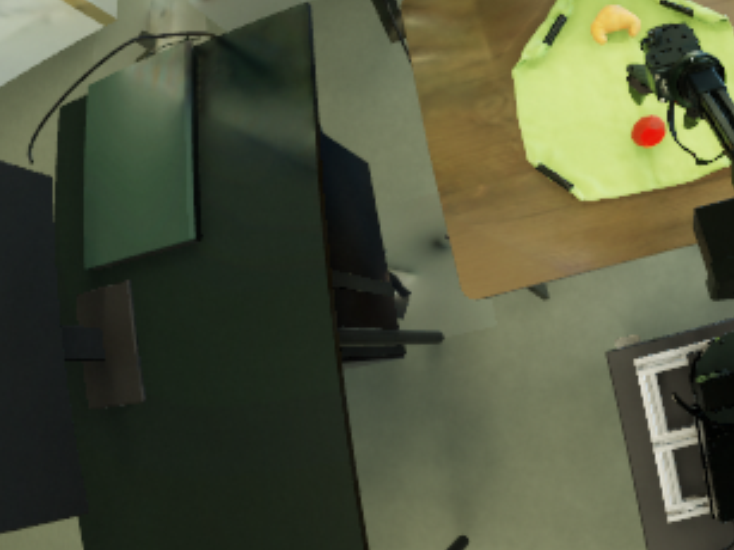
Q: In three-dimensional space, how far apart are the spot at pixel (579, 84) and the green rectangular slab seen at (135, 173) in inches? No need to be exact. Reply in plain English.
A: Just about 30 inches.
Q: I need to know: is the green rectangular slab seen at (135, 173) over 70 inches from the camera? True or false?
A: False
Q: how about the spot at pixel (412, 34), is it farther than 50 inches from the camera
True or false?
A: False
